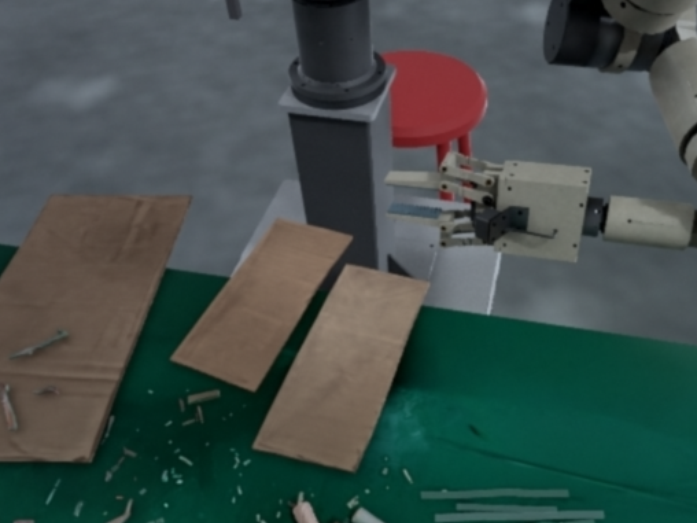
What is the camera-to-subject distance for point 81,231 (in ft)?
2.470

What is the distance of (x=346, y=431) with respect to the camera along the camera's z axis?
0.537m

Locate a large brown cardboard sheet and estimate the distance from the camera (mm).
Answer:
[74,246], 737 mm

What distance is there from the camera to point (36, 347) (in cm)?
62.8

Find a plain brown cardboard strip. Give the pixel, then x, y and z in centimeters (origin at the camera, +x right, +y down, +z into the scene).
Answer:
(328, 393), at (-1.7, 11.9, 56.6)

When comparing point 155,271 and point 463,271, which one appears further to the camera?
point 463,271

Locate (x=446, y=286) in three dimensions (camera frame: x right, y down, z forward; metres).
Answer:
(0.186, 0.049, 1.195)

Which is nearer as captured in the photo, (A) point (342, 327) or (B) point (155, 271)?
(A) point (342, 327)

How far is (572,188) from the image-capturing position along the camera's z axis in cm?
57.4

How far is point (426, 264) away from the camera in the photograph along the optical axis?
1.226m

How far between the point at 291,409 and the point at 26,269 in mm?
355

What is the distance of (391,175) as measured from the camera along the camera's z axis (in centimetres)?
65.8

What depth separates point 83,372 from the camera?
1.999 feet

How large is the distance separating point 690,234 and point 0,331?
25.99 inches

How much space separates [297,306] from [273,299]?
2.7 centimetres

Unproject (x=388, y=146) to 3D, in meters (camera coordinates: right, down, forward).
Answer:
(0.066, -0.178, 1.028)

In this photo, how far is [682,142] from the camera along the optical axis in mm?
582

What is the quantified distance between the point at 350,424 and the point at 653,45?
49.3 cm
